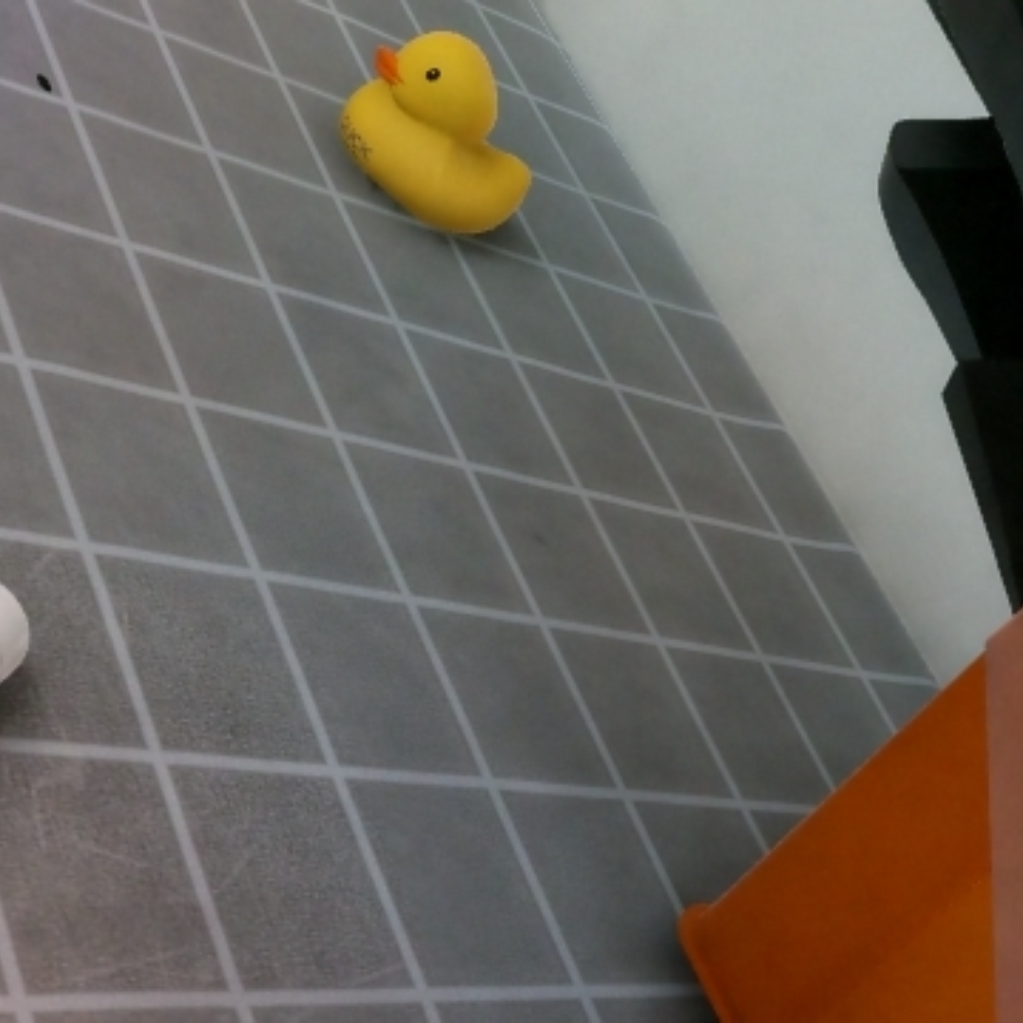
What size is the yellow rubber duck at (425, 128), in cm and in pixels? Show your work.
Actual span ≈ 5.1 cm
Opposite edges: (396, 51), (464, 232)
Span in the image = √((464 − 396)² + (232 − 51)²) = 193 px
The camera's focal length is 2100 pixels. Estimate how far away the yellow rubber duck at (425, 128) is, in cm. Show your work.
Distance from the camera = focal length × actual span / span in the image = 2100 × 5.1 / 193 = 55.5 cm
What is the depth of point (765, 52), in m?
0.674
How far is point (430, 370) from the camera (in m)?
0.514
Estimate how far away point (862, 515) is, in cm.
61.5
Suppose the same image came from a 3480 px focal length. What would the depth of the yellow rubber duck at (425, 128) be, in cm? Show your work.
Distance from the camera = focal length × actual span / span in the image = 3480 × 5.1 / 193 = 92.0 cm
